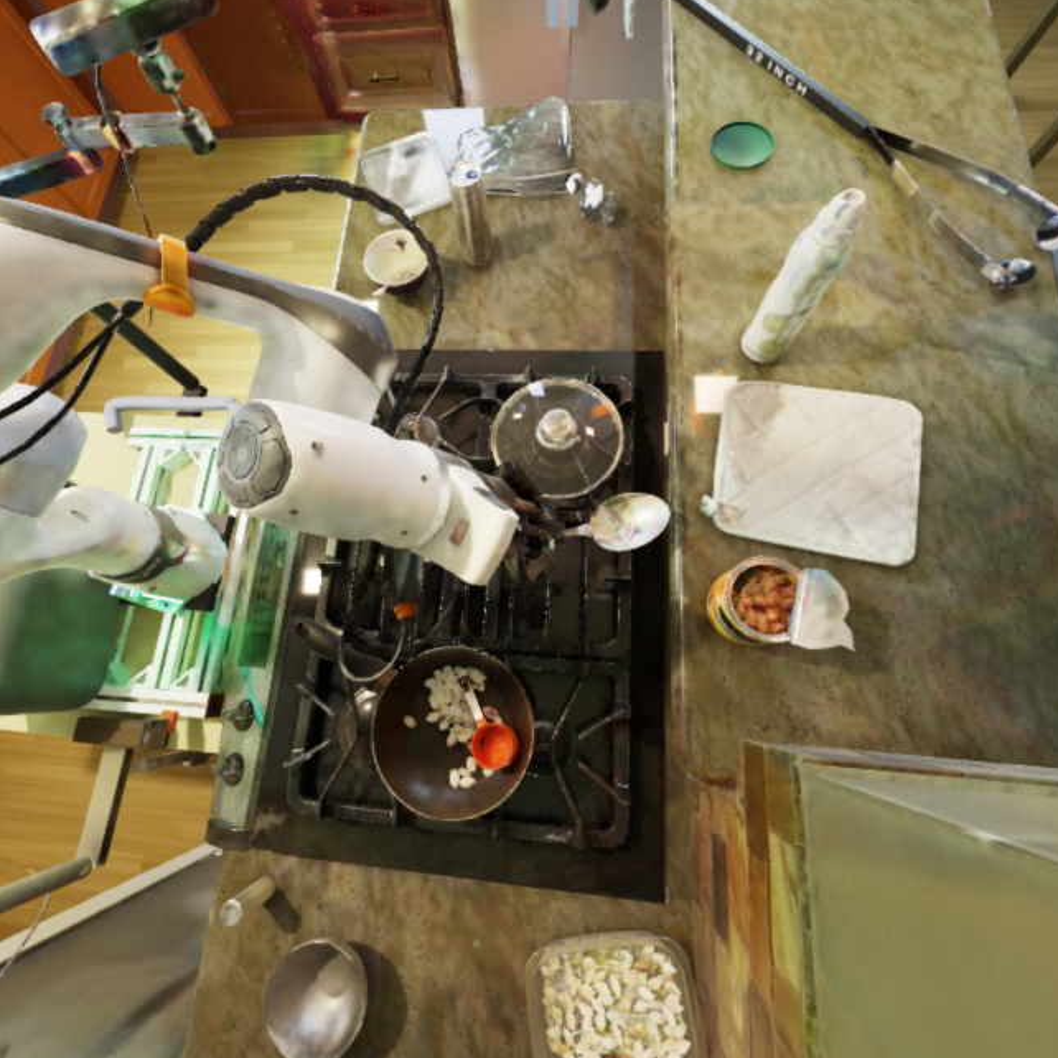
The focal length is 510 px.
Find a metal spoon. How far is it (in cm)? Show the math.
Pixel: (620, 528)
Opposite edges: (601, 504), (628, 550)
Span in pixels = sqrt((628 - 601)^2 + (550 - 504)^2) = 53 px
Actual span ≈ 6.4 cm
Distance = focal length * actual span / span in pixels = 510 * 6.4 / 53 = 61.6 cm
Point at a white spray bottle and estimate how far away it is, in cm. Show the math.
Pixel: (781, 313)
Opposite edges: (749, 357), (835, 229)
Span in pixels = sqrt((835 - 749)^2 + (357 - 229)^2) = 154 px
Actual span ≈ 17.2 cm
Distance = focal length * actual span / span in pixels = 510 * 17.2 / 154 = 57.0 cm
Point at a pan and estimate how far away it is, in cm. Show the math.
Pixel: (421, 767)
Opposite edges: (414, 657), (490, 810)
Span in pixels = sqrt((490 - 414)^2 + (810 - 657)^2) = 171 px
Actual span ≈ 20.2 cm
Distance = focal length * actual span / span in pixels = 510 * 20.2 / 171 = 60.2 cm
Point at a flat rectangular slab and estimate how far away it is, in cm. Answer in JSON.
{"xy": [852, 473], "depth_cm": 57.4}
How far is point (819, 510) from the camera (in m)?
0.567
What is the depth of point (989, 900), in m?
0.238
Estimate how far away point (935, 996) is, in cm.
26.8
